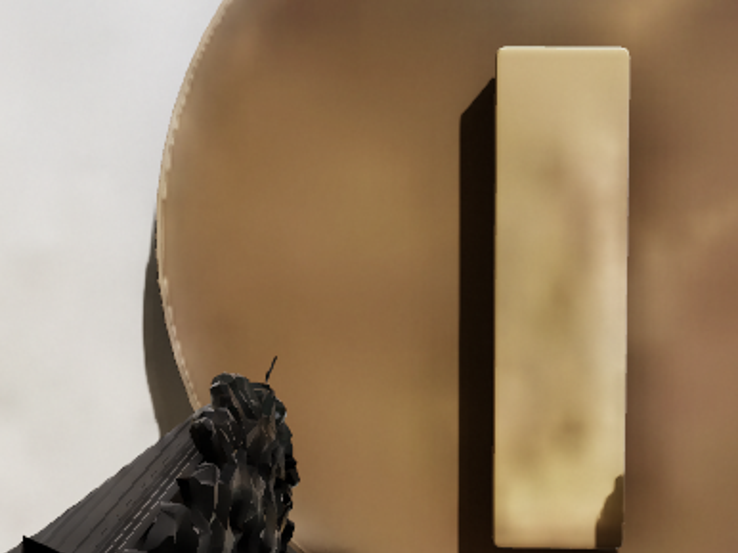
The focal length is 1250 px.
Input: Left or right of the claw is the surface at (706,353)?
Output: right
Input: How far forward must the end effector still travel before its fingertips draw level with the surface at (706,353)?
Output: 3.8 cm
